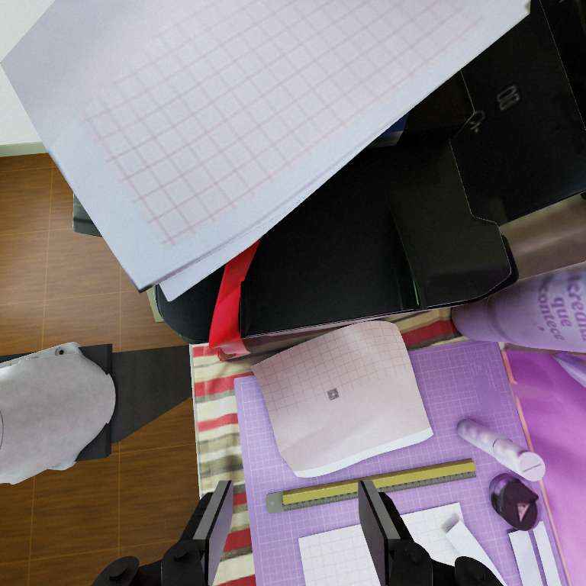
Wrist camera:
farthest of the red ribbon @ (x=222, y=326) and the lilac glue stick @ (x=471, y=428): the lilac glue stick
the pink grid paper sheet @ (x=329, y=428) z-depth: 0.375 metres
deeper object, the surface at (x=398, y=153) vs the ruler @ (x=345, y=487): the ruler @ (x=345, y=487)
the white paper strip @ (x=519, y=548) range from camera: 0.356 metres
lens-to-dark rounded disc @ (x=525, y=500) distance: 0.355 metres
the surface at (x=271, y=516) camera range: 0.366 metres
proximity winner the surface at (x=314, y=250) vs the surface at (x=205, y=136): the surface at (x=205, y=136)
